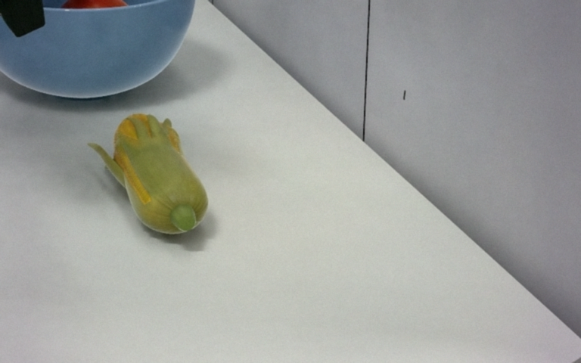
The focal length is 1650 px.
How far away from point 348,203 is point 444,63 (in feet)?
0.408

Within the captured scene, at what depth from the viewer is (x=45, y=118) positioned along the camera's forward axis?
1.355 meters

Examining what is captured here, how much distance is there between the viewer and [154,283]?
3.538ft

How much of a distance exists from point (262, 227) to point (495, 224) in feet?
0.536

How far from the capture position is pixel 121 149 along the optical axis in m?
1.206

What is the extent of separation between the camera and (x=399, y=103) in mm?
1265

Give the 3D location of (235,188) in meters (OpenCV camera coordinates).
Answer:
(-0.041, 0.005, 1.229)

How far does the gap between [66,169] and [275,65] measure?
0.304 metres

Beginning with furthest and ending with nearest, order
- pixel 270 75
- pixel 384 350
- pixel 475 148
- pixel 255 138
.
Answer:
pixel 270 75, pixel 255 138, pixel 475 148, pixel 384 350

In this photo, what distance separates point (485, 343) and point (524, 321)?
4.3cm

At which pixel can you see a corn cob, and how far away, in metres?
(144, 141), 1.191 metres

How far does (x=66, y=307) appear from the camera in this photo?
1043 millimetres

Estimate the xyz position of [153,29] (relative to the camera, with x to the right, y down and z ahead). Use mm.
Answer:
(-111, -123, 1334)

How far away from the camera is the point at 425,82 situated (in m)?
1.216

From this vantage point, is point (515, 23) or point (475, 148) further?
point (475, 148)

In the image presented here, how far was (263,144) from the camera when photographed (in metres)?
1.314

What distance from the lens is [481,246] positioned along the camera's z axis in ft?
3.805

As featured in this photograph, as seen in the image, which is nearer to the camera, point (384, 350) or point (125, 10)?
point (384, 350)
